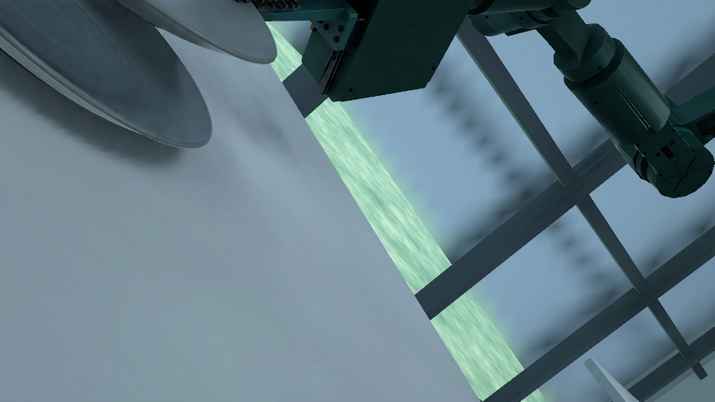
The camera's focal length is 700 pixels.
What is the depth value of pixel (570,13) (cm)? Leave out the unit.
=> 59.9
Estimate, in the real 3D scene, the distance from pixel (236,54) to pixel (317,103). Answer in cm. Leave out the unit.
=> 166.4
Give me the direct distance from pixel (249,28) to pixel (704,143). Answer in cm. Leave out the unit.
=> 58.2
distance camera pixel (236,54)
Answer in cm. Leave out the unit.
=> 26.8
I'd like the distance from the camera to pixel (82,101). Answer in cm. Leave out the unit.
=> 25.7
